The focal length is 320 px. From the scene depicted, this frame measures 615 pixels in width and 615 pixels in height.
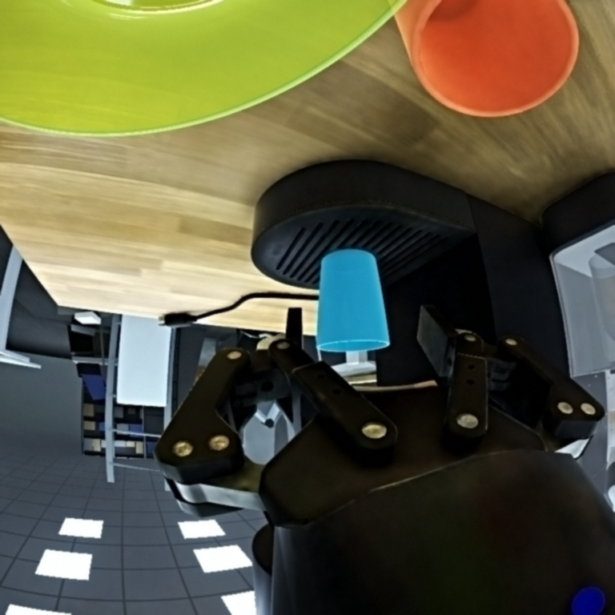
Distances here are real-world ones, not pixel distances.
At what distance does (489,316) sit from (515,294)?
29 mm

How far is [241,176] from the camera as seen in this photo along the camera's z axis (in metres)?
0.157

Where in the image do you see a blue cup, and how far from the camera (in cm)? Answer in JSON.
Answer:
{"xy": [342, 313], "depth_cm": 16.5}

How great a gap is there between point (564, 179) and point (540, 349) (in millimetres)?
104

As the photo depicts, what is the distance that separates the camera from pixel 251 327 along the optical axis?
516mm

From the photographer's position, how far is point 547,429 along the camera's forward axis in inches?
3.04

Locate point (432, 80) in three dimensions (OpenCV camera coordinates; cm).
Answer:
(2.7, -4.9, 5.3)

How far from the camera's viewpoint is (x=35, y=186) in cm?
13.5

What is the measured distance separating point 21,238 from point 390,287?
309mm

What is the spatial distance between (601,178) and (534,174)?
48 mm

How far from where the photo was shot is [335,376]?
0.096m

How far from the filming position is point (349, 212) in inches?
5.56

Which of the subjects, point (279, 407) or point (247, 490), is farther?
point (279, 407)

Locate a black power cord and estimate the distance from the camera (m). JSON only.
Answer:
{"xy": [175, 318], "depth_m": 0.414}

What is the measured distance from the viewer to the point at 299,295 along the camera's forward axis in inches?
13.72

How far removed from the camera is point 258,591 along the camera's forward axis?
0.117 m

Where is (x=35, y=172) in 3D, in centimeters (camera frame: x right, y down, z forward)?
(-15.5, -7.7, 12.4)

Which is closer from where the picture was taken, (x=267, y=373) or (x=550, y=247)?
(x=267, y=373)
